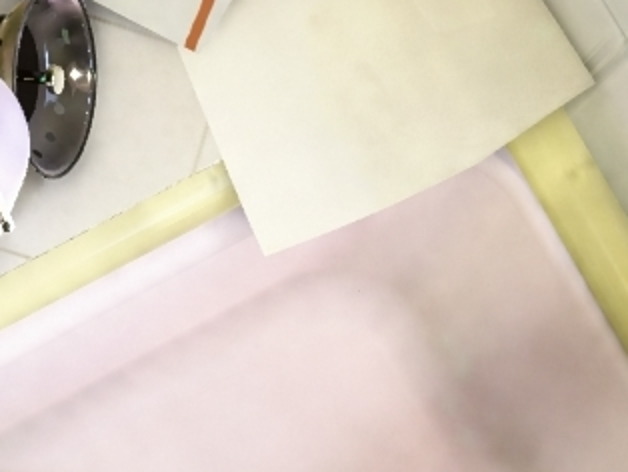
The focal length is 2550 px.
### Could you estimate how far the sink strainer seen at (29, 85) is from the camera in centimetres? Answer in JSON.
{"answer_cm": 107.0}

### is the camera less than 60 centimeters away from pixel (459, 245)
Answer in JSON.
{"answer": false}

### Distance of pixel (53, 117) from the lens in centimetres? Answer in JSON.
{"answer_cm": 108.1}

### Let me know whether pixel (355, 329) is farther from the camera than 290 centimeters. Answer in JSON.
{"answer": false}

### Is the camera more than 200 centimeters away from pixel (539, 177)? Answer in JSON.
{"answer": false}

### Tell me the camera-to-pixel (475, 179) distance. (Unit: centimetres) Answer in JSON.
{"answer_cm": 115.9}

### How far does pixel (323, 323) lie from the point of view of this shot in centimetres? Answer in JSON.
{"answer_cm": 127.6}

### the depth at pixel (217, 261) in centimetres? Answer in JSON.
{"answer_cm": 113.1}

